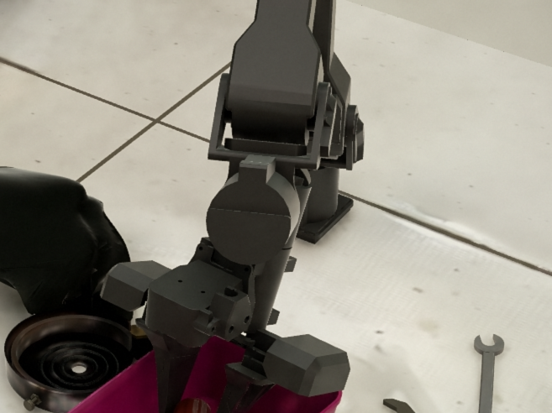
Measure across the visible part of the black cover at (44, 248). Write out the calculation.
Physical size ≈ 11.6 cm
Edge pixels: (36, 313), (55, 174)
Size in pixels = √((55 - 36)² + (313 - 174)²) = 140 px
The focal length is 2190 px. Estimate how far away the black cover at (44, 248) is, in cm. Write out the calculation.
Distance from the camera = focal length · physical size / size in pixels = 2190 · 11.6 / 140 = 181.5 cm
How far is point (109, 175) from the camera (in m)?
1.929
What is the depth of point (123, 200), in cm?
190.0
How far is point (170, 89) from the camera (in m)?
2.046
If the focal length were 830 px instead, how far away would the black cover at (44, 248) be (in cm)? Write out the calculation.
Distance from the camera = focal length · physical size / size in pixels = 830 · 11.6 / 140 = 68.8 cm
